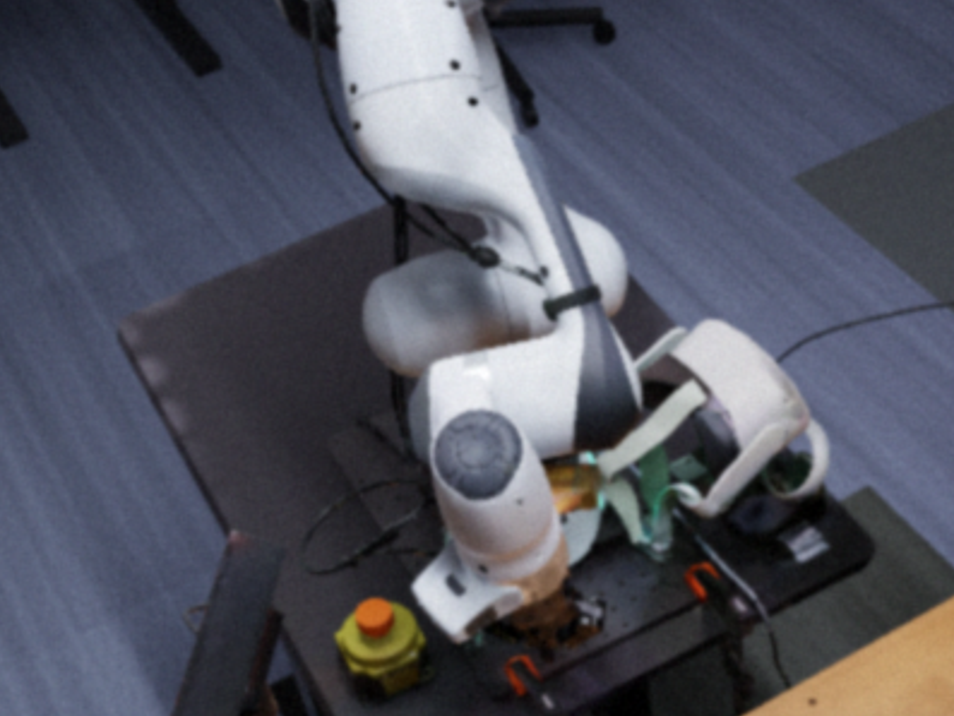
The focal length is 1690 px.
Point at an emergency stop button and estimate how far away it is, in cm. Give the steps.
Position in the image: (390, 657)
Endpoints: (343, 668), (420, 630)
Size in pixels = sqrt((420 - 343)^2 + (668 - 630)^2) = 86 px
Actual size ≈ 9.0 cm
Distance = focal length * actual size / size in pixels = 1690 * 9.0 / 86 = 176.9 cm
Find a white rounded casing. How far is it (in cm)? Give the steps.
Position in the image: (712, 368)
Endpoints: (612, 504), (764, 353)
Size in pixels = sqrt((764 - 612)^2 + (504 - 353)^2) = 214 px
Actual size ≈ 23.1 cm
Distance = focal length * actual size / size in pixels = 1690 * 23.1 / 214 = 182.4 cm
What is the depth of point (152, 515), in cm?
319.4
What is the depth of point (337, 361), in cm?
215.8
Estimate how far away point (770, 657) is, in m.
2.815
